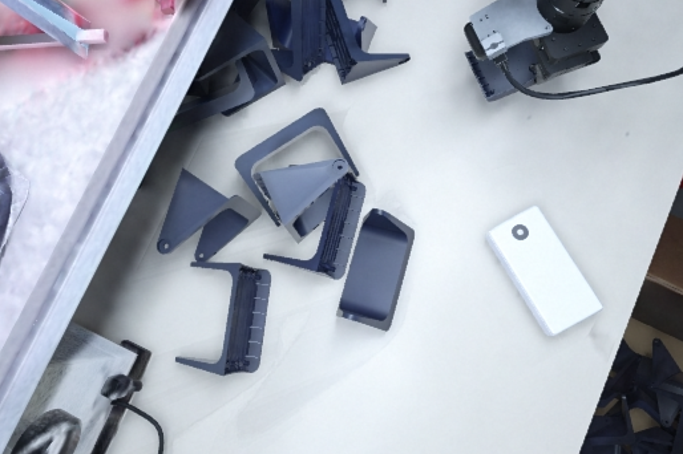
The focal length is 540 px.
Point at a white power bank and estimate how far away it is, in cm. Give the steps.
Location: (517, 251)
Opposite edges: (510, 217), (576, 323)
Span in pixels = sqrt((576 - 510)^2 + (323 - 217)^2) = 125 px
True span ≈ 14.9 cm
Depth = focal length * true span / span in pixels = 540 * 14.9 / 125 = 64.4 cm
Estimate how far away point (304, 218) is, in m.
0.733
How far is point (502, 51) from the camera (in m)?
0.559
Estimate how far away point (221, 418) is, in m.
0.708
